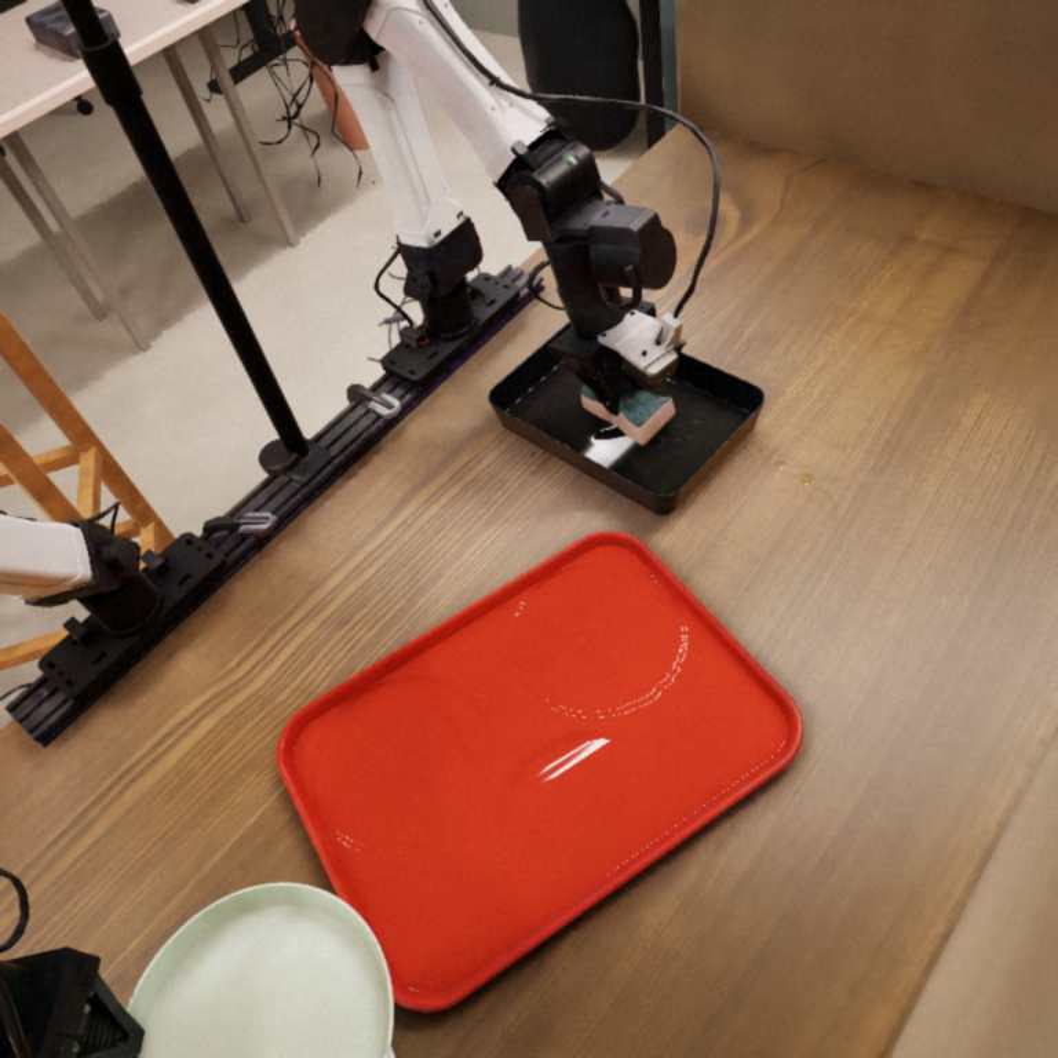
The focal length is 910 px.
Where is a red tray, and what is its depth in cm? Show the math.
Pixel: (550, 741)
Opposite edges: (333, 888), (713, 617)
Apparent size = √((713 − 333)² + (888 − 617)²) = 467 px
True size ≈ 40.9 cm
Depth = focal length × true size ÷ apparent size = 910 × 40.9 ÷ 467 = 79.7 cm
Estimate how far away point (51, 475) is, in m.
2.26
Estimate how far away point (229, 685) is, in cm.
90.4
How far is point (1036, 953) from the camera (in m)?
0.32
